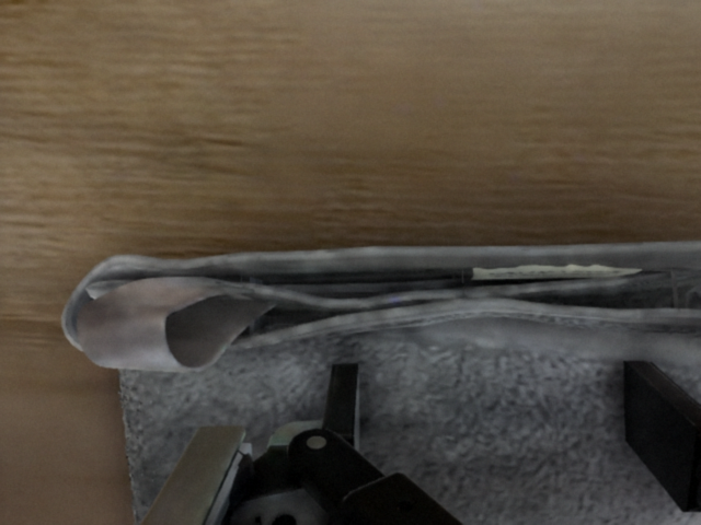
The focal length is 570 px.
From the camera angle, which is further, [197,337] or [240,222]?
[240,222]

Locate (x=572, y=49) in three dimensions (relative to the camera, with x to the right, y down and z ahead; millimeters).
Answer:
(57, -55, 148)

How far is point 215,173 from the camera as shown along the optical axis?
0.162m

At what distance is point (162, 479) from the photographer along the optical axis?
0.555 ft

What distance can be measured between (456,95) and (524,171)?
0.028 m

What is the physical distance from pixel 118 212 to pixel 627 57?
146 mm

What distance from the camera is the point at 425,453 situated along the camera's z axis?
0.524 ft

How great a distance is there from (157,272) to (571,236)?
111 mm

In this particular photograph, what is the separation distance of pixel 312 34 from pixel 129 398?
0.115 meters

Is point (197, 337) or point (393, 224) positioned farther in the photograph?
point (393, 224)

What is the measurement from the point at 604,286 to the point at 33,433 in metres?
0.182

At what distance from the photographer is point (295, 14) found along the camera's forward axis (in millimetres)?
150

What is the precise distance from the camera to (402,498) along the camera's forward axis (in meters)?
0.092

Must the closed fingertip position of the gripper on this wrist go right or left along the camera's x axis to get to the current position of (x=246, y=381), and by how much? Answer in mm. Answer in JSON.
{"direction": "left", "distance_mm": 68}

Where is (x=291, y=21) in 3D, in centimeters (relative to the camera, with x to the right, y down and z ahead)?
(-1.5, -6.3, 15.0)

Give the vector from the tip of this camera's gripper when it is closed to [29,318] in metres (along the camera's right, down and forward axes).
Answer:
(-0.139, -0.017, 0.009)

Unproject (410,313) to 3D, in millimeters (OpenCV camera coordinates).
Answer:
(14, 12, 134)

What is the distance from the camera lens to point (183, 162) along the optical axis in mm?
162

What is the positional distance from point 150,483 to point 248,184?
0.310ft

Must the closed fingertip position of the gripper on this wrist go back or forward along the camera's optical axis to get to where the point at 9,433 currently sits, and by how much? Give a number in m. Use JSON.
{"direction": "forward", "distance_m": 0.020}

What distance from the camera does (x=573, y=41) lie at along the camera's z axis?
0.482 feet

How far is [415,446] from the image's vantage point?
0.526ft

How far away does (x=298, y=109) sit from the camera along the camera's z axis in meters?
0.156

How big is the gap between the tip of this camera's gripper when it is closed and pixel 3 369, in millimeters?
150
